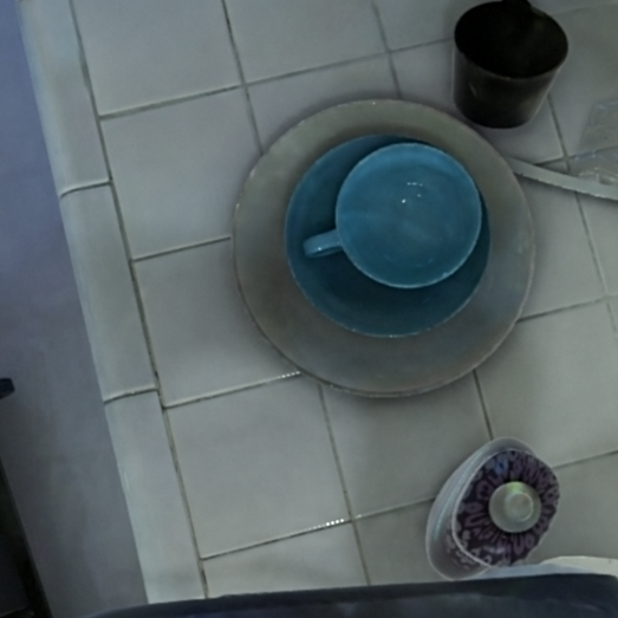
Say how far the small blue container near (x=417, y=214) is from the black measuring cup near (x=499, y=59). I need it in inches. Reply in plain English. Looks like 5.4 inches.
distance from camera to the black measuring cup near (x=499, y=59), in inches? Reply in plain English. Approximately 34.1 inches.
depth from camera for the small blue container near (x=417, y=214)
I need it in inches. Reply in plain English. 33.1 inches from the camera.
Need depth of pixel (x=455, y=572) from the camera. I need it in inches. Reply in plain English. Looks like 27.6 inches.
